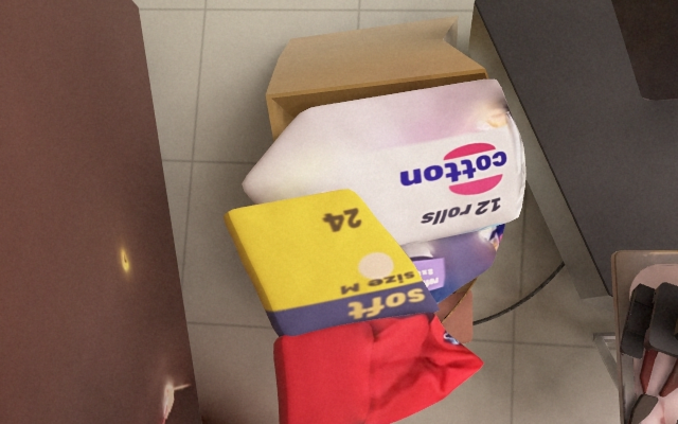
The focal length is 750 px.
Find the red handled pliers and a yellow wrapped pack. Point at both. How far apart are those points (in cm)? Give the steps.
Red handled pliers: at (641, 407), depth ≈ 75.9 cm
Yellow wrapped pack: at (321, 257), depth ≈ 83.8 cm
Gap across the image ≈ 35.7 cm
Depth gap = 83.8 − 75.9 = 7.9 cm
Straight-line distance = √(gap across the image² + depth gap²) = √(35.7² + 7.9²) = 36.6 cm
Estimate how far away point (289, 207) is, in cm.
85.4
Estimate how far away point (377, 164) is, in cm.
92.3
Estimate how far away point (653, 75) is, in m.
0.545
